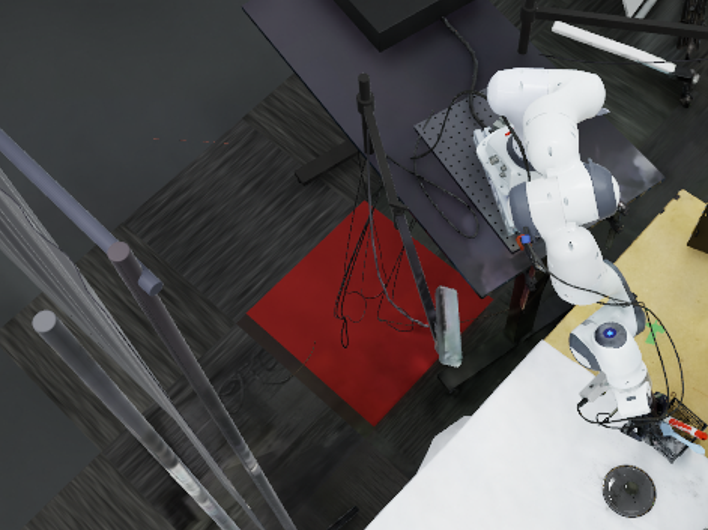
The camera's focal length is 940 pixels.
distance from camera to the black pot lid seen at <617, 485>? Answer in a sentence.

The camera is 7.2 ft from the black pot lid seen at <617, 485>.

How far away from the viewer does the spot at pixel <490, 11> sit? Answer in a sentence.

That's 8.9 ft.

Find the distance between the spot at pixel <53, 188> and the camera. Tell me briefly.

About 4.0 ft from the camera.

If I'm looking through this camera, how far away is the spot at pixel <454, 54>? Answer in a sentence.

It's about 8.7 ft away.

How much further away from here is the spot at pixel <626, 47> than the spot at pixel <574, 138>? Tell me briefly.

Around 5.5 ft, I think.

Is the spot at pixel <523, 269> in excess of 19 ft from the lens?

No

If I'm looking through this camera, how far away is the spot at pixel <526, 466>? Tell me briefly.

Roughly 7.3 ft.

